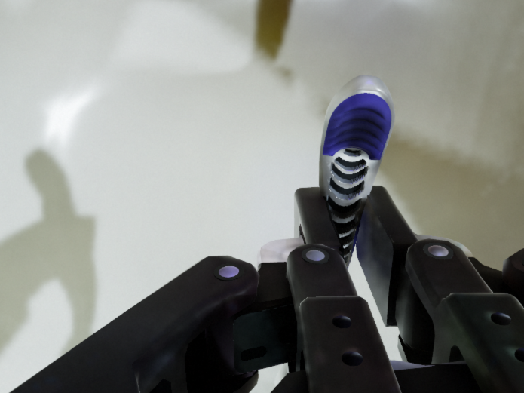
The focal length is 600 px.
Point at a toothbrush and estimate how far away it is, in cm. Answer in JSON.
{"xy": [346, 133], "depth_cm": 14.6}
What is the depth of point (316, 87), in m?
0.223
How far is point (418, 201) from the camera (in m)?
0.253
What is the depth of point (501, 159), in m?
0.239
